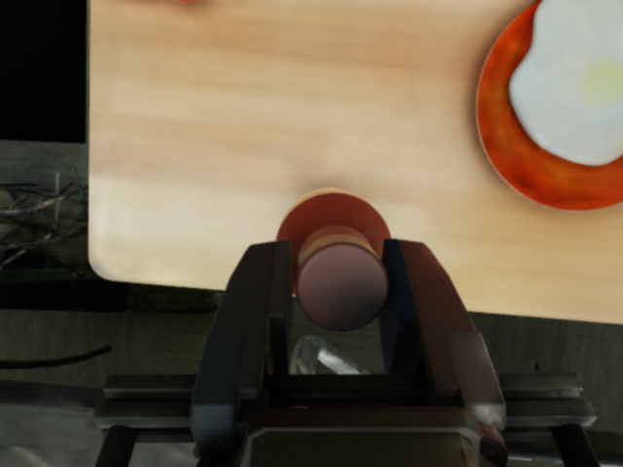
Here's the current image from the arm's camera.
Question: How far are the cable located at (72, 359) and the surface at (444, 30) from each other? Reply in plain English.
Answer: Somewhere around 377 mm.

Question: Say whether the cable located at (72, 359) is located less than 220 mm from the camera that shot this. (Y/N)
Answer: N

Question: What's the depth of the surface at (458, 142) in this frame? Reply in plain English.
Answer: Its depth is about 219 mm.

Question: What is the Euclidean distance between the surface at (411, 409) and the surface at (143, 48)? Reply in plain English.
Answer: Somewhere around 205 mm.

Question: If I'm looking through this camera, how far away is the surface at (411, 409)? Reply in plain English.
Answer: 62 mm, roughly.

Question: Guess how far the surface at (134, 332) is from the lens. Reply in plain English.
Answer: About 824 mm from the camera.

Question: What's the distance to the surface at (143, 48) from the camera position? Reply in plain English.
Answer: The camera is 213 mm from the surface at (143, 48).

